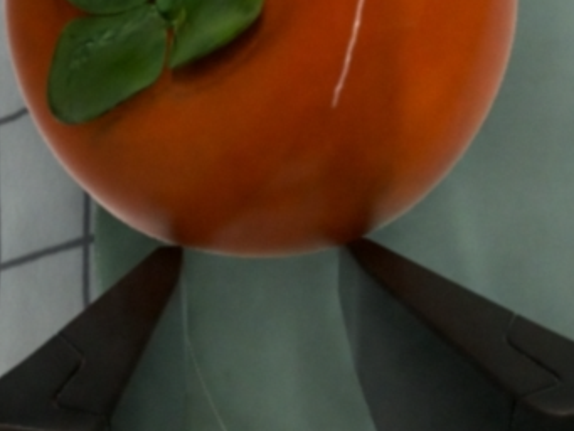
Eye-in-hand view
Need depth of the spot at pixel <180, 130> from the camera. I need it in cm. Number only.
8.8
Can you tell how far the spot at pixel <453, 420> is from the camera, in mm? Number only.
72
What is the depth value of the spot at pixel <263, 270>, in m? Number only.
0.155
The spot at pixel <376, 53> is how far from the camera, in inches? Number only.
3.1
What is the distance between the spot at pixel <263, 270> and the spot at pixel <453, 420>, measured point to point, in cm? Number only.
8.7
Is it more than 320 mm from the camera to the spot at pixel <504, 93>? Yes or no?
no
